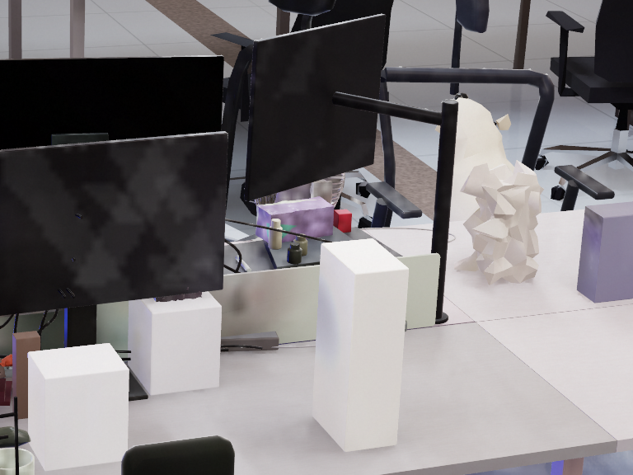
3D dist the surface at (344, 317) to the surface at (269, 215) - 0.67 m
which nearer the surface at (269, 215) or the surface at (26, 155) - The surface at (26, 155)
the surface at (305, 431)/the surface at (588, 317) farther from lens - The surface at (588, 317)
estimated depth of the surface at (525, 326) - 4.07 m
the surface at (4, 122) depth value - 3.69 m
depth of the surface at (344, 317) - 3.42 m
